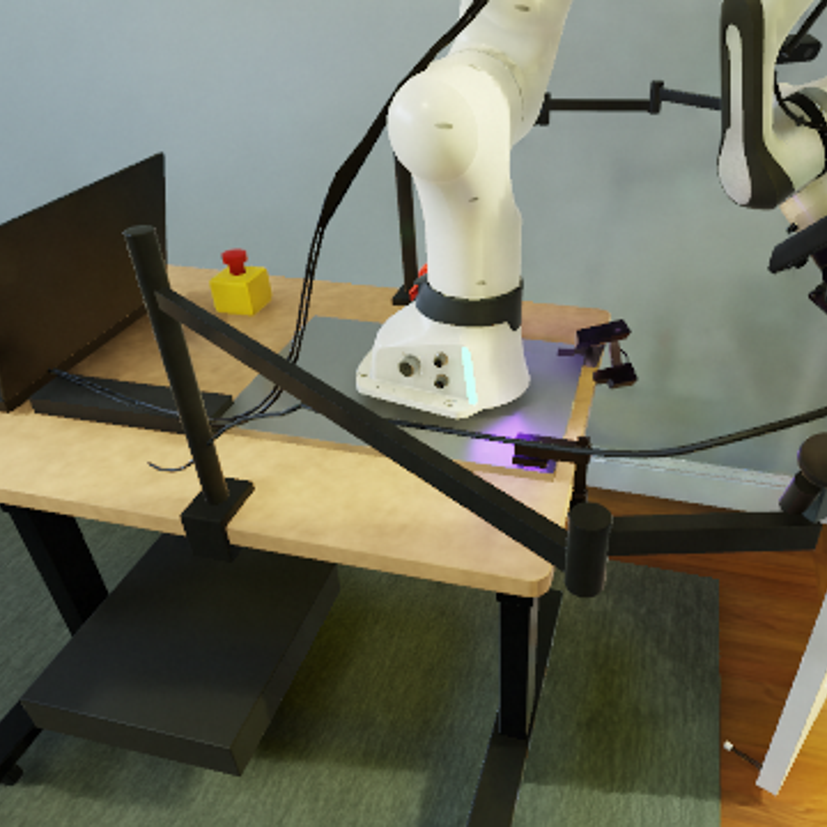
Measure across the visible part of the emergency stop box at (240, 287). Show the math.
Physical span ≈ 10.4 cm
Edge pixels: (232, 248), (246, 314)
Span in pixels = √((246 − 232)² + (314 − 248)²) = 67 px
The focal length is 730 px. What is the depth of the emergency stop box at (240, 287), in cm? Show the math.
Depth = focal length × physical span ÷ span in pixels = 730 × 10.4 ÷ 67 = 113.3 cm
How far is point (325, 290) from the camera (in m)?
1.246
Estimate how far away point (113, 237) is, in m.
1.024
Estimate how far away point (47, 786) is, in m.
1.382
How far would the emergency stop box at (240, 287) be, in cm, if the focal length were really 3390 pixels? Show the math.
Depth = focal length × physical span ÷ span in pixels = 3390 × 10.4 ÷ 67 = 526.2 cm
